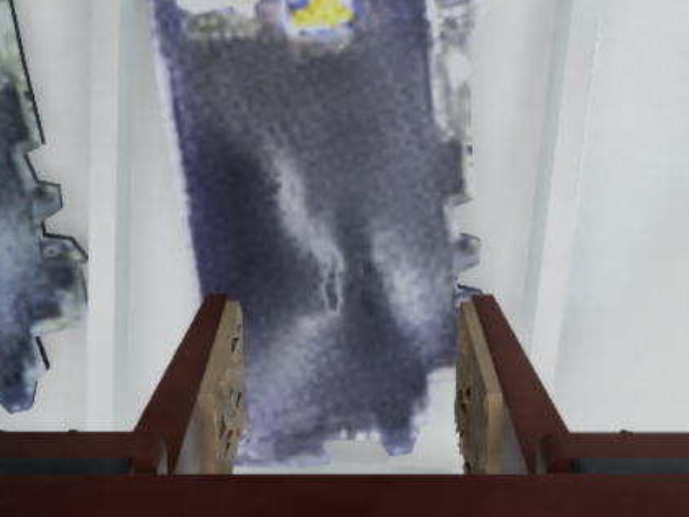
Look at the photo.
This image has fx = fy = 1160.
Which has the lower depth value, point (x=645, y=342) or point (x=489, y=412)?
point (x=489, y=412)
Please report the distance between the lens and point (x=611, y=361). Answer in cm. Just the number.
21.5
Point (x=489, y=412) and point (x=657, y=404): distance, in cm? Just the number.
7.4
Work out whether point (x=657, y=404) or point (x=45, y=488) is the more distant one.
point (x=657, y=404)
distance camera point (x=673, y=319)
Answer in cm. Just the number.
21.2
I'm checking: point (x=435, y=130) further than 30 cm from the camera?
nope
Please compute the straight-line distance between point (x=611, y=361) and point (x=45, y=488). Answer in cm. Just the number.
13.1
